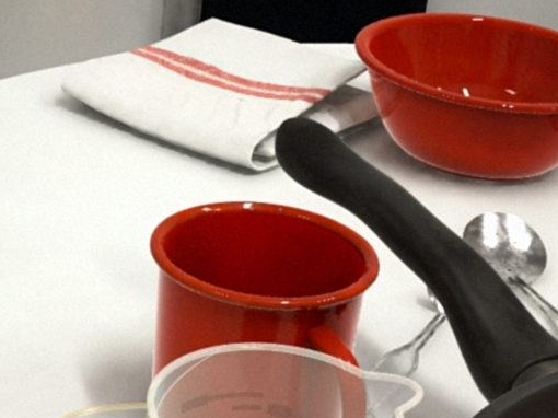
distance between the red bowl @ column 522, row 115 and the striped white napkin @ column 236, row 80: 199 mm
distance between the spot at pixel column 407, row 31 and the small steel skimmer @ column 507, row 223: 216 mm
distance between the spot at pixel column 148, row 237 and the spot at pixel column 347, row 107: 222 mm
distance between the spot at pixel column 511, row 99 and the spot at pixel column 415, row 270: 387 mm
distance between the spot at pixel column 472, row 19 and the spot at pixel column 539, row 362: 445 mm
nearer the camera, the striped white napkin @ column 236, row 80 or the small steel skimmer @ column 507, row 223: The small steel skimmer
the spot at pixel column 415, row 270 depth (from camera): 644 mm
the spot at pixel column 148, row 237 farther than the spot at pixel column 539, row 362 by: 194 mm
